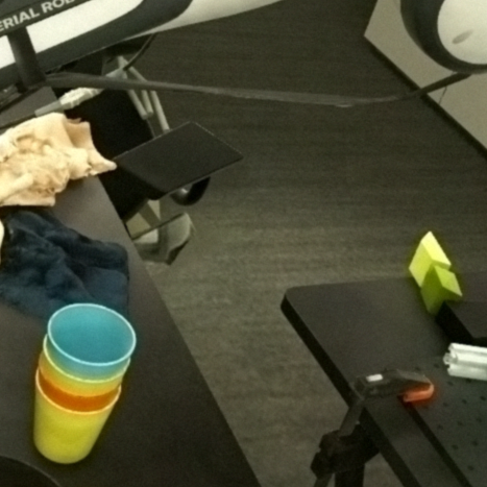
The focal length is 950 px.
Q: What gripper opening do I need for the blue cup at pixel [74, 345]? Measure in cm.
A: 7.6 cm
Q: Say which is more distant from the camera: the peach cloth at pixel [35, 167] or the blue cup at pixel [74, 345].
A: the peach cloth
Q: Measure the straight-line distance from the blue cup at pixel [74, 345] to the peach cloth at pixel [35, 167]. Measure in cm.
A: 33.9 cm
